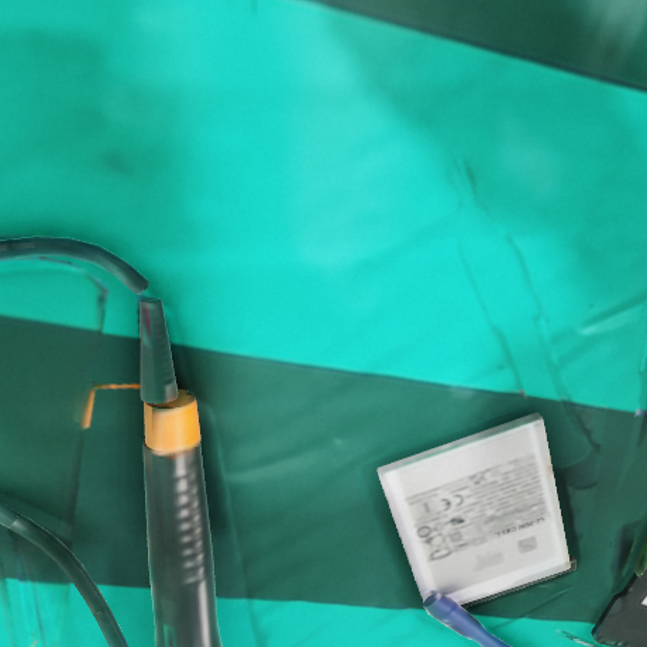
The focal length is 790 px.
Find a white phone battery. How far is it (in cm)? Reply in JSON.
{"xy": [444, 519], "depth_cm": 25.3}
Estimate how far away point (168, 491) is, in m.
0.215
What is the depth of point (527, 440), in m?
0.243
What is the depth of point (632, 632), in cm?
29.7
